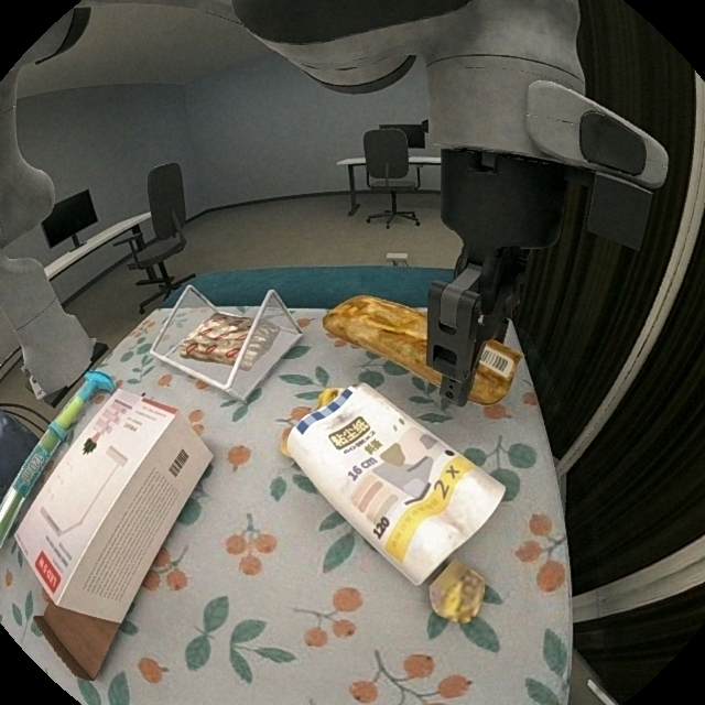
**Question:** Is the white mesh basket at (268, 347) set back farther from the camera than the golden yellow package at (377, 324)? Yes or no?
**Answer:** yes

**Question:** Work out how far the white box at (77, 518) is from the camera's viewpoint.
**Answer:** 14.1 centimeters

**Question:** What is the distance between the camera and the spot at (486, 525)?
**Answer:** 21.2 centimeters

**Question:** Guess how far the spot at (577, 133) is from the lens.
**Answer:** 7.9 centimeters

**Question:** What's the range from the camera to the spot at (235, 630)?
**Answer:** 15.4 centimeters

